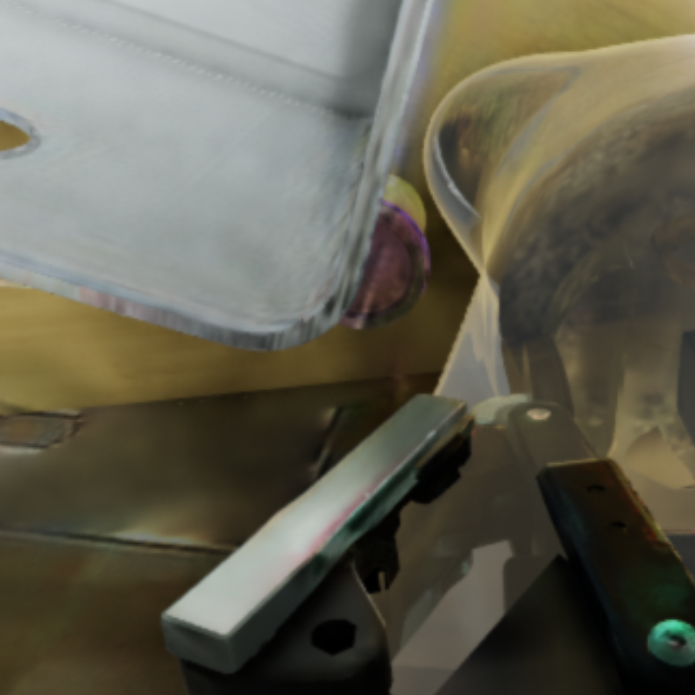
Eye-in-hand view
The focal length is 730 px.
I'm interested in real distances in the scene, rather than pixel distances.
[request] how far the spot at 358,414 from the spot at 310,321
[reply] Close to 17.2cm.
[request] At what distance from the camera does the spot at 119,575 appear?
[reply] I'd say 26.8cm.
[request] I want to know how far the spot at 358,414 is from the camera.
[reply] Close to 32.5cm.
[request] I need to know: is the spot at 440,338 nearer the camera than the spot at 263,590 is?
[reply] no
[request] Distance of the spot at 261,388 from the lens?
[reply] Somewhere near 36.6cm.
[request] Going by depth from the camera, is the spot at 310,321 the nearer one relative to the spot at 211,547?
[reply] yes
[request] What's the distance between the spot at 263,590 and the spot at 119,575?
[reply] Close to 20.3cm.
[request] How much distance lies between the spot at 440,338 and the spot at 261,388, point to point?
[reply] It comes to 9.2cm.
